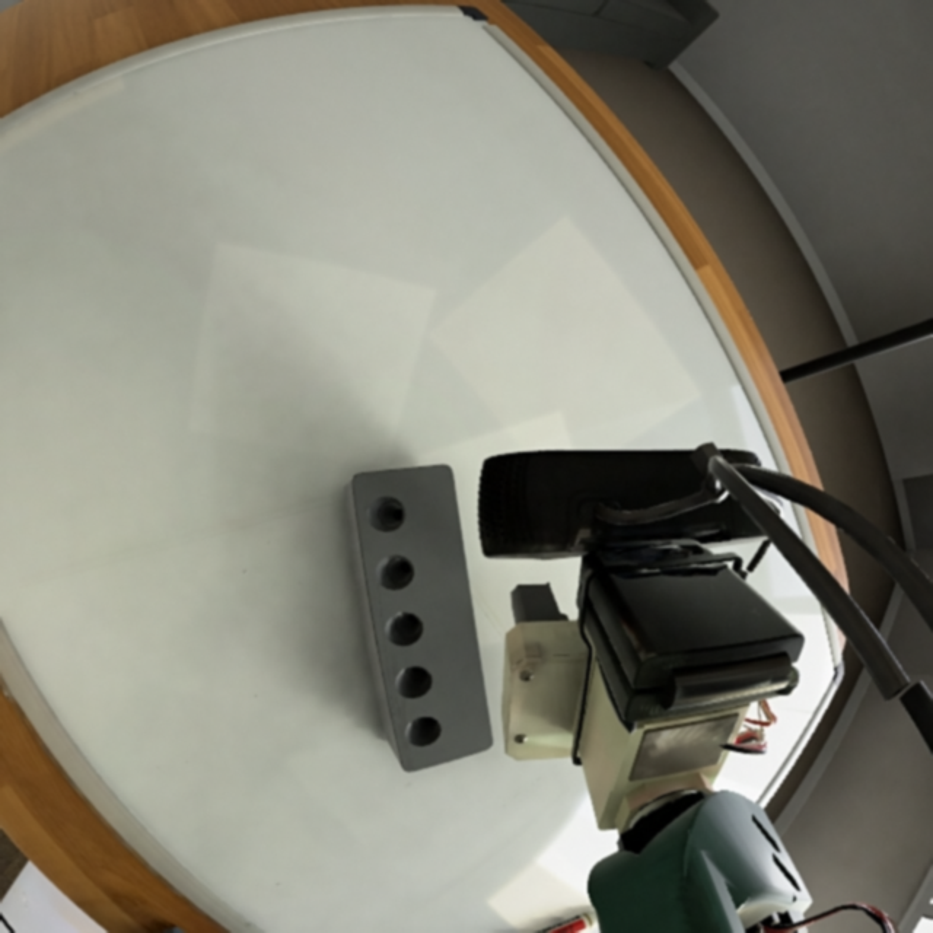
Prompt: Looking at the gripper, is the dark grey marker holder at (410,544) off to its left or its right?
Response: left

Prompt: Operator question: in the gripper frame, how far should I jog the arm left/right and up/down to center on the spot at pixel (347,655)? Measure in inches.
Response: 2.6in left, 1.6in down

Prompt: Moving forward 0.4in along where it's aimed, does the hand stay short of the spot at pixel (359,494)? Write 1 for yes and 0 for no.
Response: 1

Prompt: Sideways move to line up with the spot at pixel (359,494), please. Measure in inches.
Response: 2.1in left

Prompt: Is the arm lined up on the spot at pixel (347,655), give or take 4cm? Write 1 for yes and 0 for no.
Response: 0

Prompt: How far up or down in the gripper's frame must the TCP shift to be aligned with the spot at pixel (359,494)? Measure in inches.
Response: 1.8in up

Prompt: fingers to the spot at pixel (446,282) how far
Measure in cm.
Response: 19.3cm

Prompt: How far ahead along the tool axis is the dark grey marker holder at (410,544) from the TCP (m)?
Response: 0.021m

